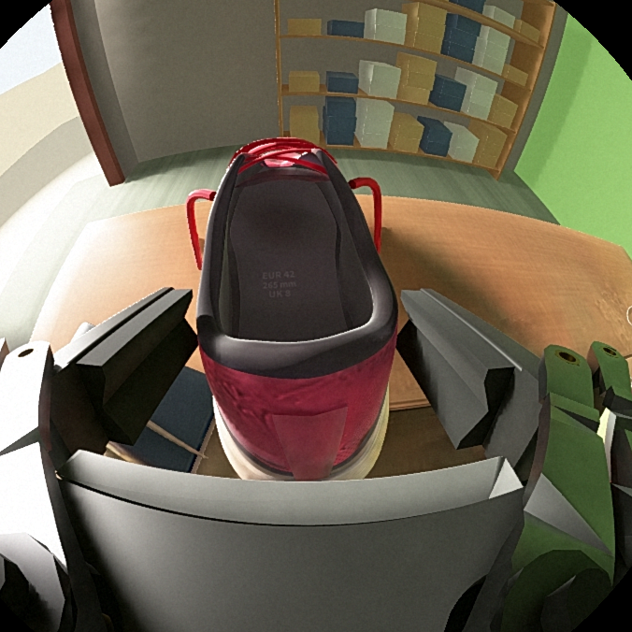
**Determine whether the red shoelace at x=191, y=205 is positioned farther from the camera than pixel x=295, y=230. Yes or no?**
no

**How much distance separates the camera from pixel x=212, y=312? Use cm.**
9.5 centimetres

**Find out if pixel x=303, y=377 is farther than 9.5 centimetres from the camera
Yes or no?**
no

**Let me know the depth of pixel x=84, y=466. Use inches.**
0.8 inches

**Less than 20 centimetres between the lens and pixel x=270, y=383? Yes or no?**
yes

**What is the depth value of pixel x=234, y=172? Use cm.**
10.9 centimetres

